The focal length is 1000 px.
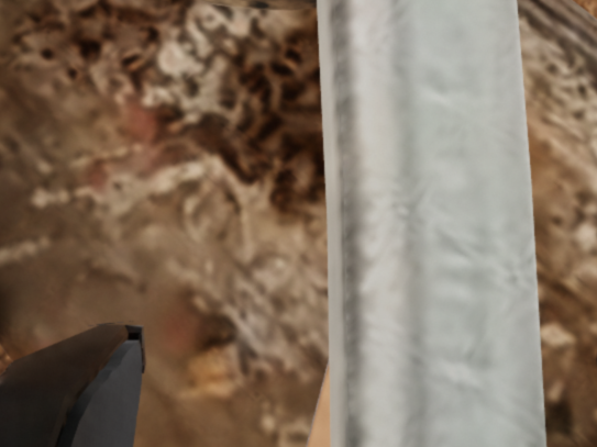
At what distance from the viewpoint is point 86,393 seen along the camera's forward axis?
0.266 ft

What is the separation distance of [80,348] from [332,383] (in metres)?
0.026

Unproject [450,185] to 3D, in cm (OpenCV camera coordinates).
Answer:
(1.6, -0.4, 10.3)

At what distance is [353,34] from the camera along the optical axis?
0.347ft

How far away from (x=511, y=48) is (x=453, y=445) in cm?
4.2

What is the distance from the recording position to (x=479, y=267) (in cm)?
10.1

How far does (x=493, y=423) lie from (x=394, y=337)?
0.013 m

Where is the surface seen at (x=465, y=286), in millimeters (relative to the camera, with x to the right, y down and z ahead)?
(17, 6, 101)

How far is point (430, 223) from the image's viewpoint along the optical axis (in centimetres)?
10.2

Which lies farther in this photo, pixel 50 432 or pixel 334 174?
pixel 334 174

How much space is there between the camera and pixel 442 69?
10.5 centimetres

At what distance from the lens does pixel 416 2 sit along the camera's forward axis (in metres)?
0.106

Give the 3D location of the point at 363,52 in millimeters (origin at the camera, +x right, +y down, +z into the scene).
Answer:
(7, -18, 105)

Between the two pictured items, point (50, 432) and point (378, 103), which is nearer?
point (50, 432)

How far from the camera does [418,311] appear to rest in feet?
0.329

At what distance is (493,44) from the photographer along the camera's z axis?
0.346 ft

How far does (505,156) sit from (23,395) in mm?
54

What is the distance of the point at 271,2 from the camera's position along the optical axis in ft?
0.736
